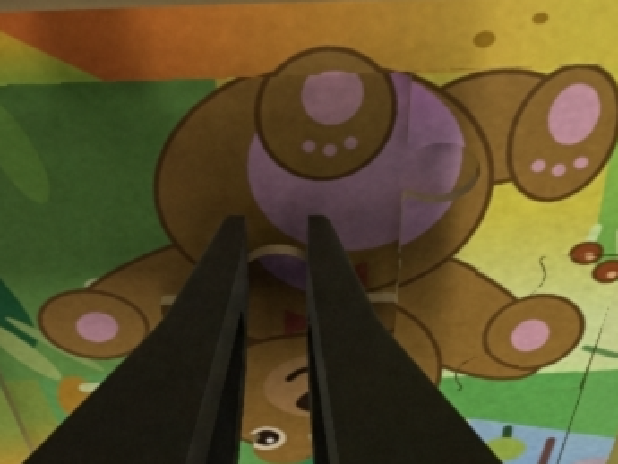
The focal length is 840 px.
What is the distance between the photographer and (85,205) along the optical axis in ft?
0.48

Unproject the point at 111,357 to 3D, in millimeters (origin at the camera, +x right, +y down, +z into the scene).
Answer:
(-41, 25, 177)

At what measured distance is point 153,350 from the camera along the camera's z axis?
9.7cm

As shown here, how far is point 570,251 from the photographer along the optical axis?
0.15 meters

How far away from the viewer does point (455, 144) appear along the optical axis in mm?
137

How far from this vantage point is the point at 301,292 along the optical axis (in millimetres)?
145

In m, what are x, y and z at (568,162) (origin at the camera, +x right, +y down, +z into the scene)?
(0.042, -0.012, 0.138)

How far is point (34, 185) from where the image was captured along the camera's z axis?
14.2 cm

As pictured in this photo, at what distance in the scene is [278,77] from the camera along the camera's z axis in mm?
127

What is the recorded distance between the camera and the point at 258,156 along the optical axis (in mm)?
139
